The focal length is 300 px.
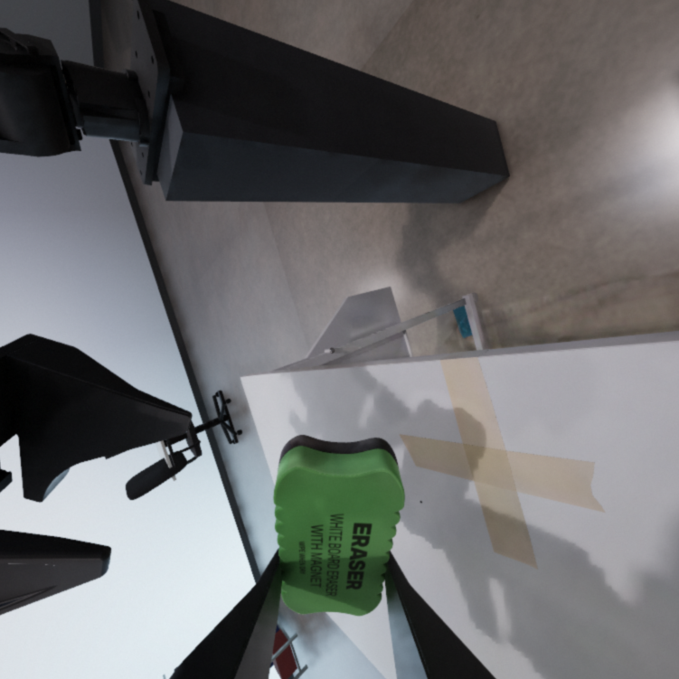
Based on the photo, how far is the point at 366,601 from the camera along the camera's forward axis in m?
0.167

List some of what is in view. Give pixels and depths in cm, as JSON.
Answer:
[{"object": "green eraser", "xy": [335, 508], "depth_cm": 12.7}]

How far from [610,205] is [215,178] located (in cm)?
78.2

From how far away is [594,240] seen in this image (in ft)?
2.211

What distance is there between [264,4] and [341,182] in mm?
1420

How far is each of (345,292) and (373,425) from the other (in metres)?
1.149

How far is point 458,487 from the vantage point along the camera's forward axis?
200 millimetres

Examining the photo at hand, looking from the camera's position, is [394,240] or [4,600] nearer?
[4,600]

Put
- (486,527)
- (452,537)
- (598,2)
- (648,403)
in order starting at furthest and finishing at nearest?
(598,2) → (452,537) → (486,527) → (648,403)

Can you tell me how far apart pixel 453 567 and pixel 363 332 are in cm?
47.2

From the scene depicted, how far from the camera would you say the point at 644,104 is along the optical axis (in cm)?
56.9

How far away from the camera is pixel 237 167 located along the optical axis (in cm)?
38.4

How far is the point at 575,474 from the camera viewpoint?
0.143 m

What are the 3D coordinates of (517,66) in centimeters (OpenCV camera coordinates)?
(41.3, -63.1, 69.4)

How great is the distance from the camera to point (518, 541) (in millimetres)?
176

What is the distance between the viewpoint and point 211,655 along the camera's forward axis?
0.101 meters

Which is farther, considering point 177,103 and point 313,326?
point 313,326

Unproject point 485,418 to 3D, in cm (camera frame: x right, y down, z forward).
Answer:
(8.3, 4.5, 17.1)
